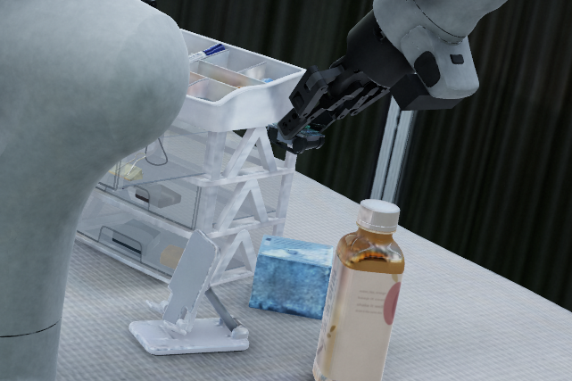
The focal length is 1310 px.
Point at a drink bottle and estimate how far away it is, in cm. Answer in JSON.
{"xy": [357, 350], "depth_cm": 122.3}
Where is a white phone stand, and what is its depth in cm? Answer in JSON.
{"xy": [196, 269], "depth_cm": 127.6}
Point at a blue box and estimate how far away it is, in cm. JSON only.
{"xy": [284, 263], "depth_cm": 140.4}
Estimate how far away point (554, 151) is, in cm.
207.3
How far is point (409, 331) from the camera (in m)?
1.435
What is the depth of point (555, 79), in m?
2.057
